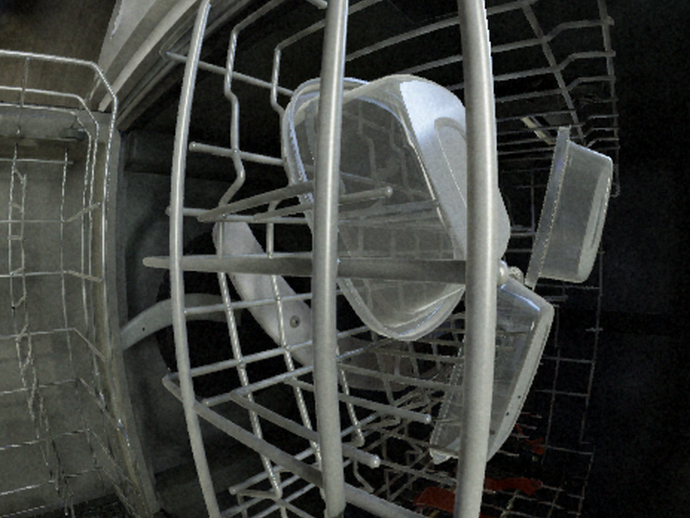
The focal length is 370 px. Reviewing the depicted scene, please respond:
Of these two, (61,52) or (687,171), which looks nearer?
(687,171)

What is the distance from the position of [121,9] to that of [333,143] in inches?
21.91

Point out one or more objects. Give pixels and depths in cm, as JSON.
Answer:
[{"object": "dishwasher rack", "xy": [321, 347], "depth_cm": 6.5}, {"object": "clear container", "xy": [580, 212], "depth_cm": 27.5}]

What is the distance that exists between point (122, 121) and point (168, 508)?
54.9 centimetres

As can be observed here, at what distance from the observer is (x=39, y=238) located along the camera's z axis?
36.3cm

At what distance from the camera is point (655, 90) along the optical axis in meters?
0.239

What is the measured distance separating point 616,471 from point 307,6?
799 millimetres

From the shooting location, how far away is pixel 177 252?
0.381 ft

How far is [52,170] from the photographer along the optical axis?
1.218ft

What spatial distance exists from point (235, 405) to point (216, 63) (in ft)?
1.805

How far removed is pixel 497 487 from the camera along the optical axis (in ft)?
1.039

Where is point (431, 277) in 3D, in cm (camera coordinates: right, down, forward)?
(1.4, 0.3, 5.6)

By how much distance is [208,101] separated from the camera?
1.213 ft

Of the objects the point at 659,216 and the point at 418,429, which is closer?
the point at 659,216

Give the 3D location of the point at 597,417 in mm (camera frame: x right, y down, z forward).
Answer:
(449, 287, 513)

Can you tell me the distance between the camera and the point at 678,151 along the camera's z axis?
0.351m

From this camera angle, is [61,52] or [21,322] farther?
[61,52]

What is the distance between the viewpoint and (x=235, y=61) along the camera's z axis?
0.932 ft
